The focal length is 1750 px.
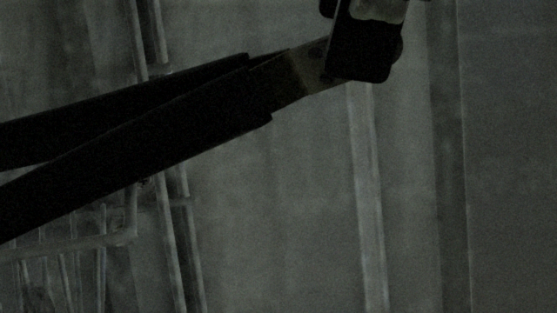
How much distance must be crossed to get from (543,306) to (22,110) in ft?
0.842

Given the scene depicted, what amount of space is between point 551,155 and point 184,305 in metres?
0.171

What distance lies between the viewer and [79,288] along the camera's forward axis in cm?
68.0

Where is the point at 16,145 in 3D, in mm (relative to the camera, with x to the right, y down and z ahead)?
(-98, -4, 654)

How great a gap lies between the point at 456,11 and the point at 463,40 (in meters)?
0.014

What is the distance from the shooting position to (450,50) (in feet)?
2.366

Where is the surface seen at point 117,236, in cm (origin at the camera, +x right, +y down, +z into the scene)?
(-5.5, 2.7, 59.8)

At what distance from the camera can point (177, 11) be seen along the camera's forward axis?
2.265 feet

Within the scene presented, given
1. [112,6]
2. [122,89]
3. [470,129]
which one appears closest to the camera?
[122,89]

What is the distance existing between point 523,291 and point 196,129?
244 mm

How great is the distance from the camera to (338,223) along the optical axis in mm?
756

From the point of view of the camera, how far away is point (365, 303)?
2.562ft

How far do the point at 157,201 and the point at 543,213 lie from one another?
17.8 centimetres

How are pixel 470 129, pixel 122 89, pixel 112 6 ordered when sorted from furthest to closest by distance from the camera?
pixel 470 129
pixel 112 6
pixel 122 89

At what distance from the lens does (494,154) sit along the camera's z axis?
750 mm

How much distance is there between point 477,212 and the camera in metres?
0.766

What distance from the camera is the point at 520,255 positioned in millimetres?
782

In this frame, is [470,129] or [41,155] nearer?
[41,155]

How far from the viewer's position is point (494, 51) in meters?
0.723

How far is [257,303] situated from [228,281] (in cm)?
1.8

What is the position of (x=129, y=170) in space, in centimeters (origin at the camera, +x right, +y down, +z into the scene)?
(-5.2, 0.5, 61.2)

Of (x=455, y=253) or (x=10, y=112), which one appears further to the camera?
(x=455, y=253)
